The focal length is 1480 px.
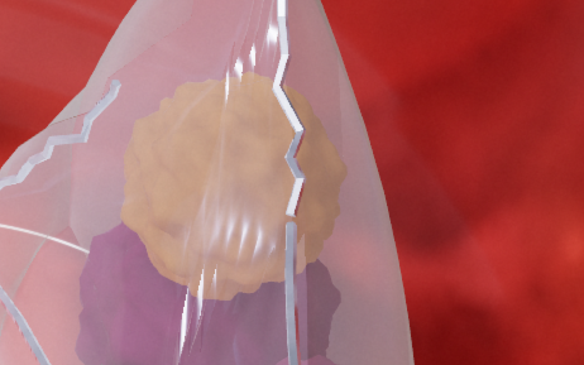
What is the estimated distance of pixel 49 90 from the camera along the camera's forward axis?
0.155 metres

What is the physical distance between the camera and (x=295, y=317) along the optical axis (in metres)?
0.090

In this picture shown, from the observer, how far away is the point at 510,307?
13.8 cm

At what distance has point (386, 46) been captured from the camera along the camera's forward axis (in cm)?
13.9

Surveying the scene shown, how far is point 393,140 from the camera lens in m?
0.143

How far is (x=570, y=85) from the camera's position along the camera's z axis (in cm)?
12.5

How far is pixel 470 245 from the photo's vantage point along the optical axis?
0.460ft

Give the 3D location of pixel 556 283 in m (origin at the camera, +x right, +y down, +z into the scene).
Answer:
(0.023, 0.009, 0.133)

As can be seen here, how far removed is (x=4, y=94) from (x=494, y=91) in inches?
2.12

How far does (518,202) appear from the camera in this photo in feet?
0.442

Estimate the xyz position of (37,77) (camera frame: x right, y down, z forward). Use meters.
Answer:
(-0.027, -0.011, 0.155)
